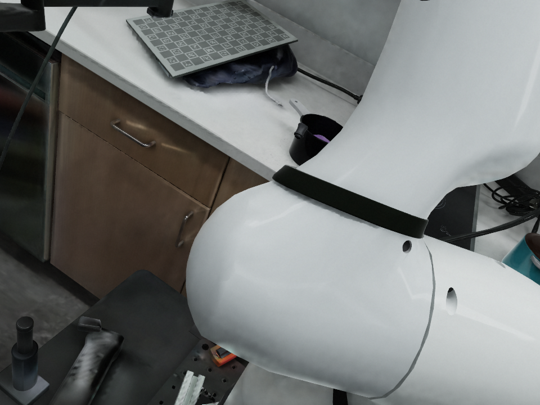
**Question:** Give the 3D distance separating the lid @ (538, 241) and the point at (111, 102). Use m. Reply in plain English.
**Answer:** My estimate is 0.934 meters.

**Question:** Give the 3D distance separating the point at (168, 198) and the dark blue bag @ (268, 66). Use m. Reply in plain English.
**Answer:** My estimate is 0.418 meters.

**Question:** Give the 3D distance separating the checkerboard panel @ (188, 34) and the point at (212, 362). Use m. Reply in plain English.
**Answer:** My estimate is 0.811 meters.

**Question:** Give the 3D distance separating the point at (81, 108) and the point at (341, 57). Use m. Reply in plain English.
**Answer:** My estimate is 0.753 meters.

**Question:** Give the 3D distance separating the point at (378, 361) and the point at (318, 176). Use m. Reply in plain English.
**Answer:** My estimate is 0.104 meters.

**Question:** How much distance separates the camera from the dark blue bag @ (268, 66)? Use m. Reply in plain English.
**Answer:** Roughly 1.079 meters.

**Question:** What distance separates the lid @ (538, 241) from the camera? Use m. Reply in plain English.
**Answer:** Around 0.803 meters.

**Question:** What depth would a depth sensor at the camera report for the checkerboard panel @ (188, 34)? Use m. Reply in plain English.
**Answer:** I'd say 1.072 meters.

